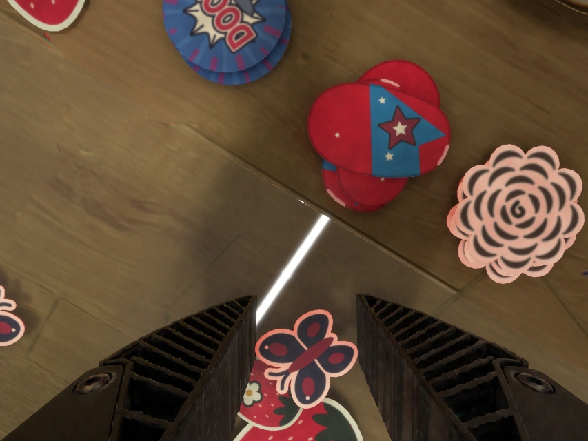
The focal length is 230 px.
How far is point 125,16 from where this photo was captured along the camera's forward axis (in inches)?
4.10

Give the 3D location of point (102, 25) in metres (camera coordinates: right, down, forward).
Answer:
(-0.084, -0.085, 0.105)

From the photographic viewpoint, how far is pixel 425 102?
97 mm

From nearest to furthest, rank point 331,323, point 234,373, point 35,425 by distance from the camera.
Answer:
point 35,425 → point 234,373 → point 331,323

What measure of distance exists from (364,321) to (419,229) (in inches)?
2.04

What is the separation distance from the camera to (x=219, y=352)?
5.4cm

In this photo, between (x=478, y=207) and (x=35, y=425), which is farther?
(x=478, y=207)

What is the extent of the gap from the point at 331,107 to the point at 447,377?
0.315ft

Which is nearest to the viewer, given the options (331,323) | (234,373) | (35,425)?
(35,425)

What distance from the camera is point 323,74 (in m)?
0.102

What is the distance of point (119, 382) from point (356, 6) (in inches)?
5.86

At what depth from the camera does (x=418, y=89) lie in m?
0.099

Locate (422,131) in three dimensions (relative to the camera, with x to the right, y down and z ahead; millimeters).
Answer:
(55, -38, 97)

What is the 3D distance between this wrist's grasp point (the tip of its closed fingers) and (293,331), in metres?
0.006

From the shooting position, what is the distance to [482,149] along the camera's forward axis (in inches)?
4.01

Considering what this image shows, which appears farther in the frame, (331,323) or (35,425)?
(331,323)

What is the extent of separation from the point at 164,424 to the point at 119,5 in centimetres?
15.3

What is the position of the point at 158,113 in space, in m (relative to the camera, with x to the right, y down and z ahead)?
(-0.060, -0.048, 0.106)

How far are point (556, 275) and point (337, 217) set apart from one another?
0.105m

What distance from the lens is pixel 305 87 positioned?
0.103 m

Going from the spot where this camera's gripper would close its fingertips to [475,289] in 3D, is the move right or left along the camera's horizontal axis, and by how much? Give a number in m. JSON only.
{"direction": "right", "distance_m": 0.079}

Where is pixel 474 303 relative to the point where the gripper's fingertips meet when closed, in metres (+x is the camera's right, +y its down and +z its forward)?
(0.079, -0.003, 0.013)

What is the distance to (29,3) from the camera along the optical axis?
0.103 metres

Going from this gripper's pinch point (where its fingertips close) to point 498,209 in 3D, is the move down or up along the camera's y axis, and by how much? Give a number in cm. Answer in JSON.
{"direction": "up", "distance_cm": 4.6}

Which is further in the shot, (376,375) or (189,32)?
(189,32)

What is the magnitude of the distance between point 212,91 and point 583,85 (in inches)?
6.46

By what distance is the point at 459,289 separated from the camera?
0.105m
